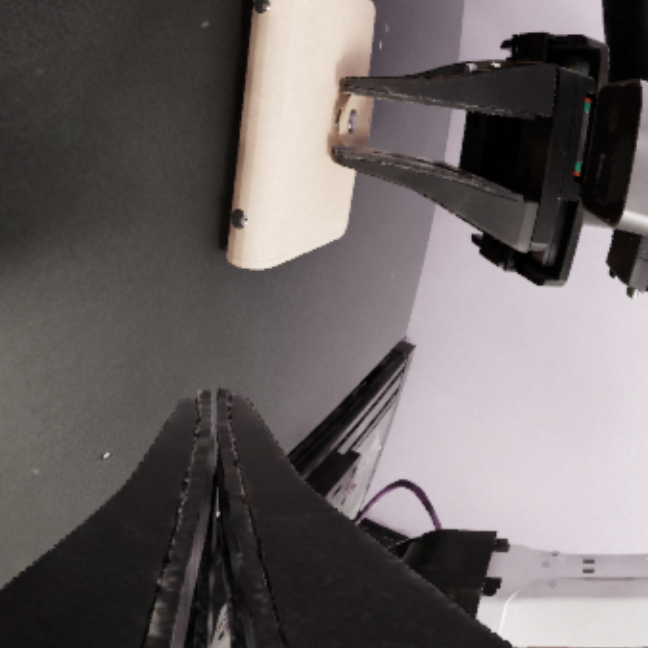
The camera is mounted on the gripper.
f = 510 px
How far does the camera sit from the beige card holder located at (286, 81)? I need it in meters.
0.146 meters
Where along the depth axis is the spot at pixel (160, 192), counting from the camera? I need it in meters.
0.138 meters
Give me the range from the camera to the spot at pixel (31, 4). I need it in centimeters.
7.8 centimeters
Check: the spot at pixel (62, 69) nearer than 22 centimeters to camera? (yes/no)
yes
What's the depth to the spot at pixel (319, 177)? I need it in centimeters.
18.6 centimeters
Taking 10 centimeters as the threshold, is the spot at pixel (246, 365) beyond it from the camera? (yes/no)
yes
